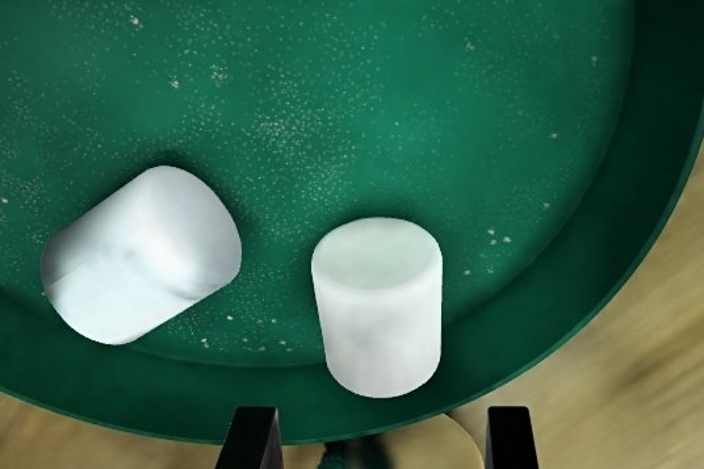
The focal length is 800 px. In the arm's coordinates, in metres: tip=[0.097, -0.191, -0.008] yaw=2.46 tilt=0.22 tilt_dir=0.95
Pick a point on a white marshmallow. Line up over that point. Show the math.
White marshmallow: pixel (176, 248)
Going straight down, the gripper lands at: (386, 351)
Offset right in the picture ≈ -0.039 m
Offset up in the picture ≈ 0.026 m
Picture right, in the arm's axes = (cos(yaw), sin(yaw)) = (cos(2.46), sin(2.46)) = (-0.777, 0.630)
Picture up, in the arm's axes = (-sin(yaw), cos(yaw)) = (-0.630, -0.777)
Move = offset right × picture right + offset up × picture up = -0.039 × (-0.777, 0.630) + 0.026 × (-0.630, -0.777) = (0.014, -0.045) m
Goal = tip + move = (0.097, -0.191) + (0.014, -0.045) = (0.111, -0.236) m
Length of the move = √(0.014² + (-0.045)²) = 0.047 m
Lined up before the move (within 0.02 m)? 0.047 ≥ 0.02, so no
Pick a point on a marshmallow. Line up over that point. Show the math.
Marshmallow: pixel (388, 268)
Going straight down, the gripper lands at: (386, 351)
Offset right in the picture ≈ 0.001 m
Offset up in the picture ≈ 0.016 m
Picture right, in the arm's axes = (cos(yaw), sin(yaw)) = (cos(2.46), sin(2.46)) = (-0.777, 0.630)
Picture up, in the arm's axes = (-sin(yaw), cos(yaw)) = (-0.630, -0.777)
Move = offset right × picture right + offset up × picture up = 0.001 × (-0.777, 0.630) + 0.016 × (-0.630, -0.777) = (-0.011, -0.012) m
Goal = tip + move = (0.097, -0.191) + (-0.011, -0.012) = (0.086, -0.203) m
Length of the move = √((-0.011)² + (-0.012)²) = 0.016 m
Lined up before the move (within 0.02 m)? 0.016 < 0.02, so yes
